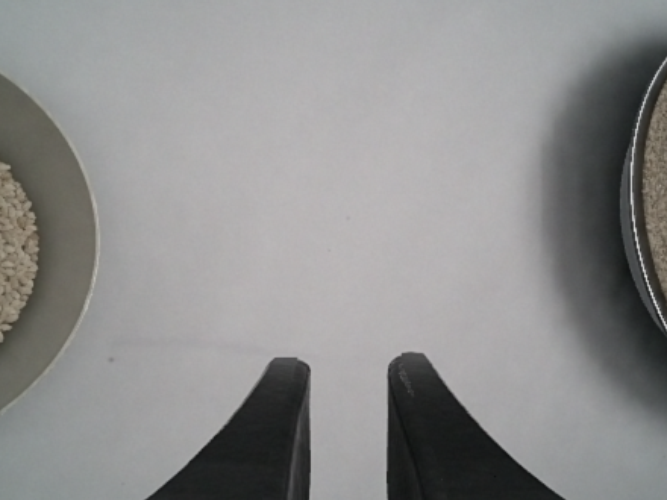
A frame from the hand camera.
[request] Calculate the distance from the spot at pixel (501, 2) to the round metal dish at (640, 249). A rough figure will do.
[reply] 6 inches
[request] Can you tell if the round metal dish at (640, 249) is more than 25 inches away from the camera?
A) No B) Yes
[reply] A
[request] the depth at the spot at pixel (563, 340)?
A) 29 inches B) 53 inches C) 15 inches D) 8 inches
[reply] C
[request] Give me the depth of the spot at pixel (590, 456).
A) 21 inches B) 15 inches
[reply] B
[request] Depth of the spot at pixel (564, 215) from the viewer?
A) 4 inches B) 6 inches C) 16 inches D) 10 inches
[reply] C
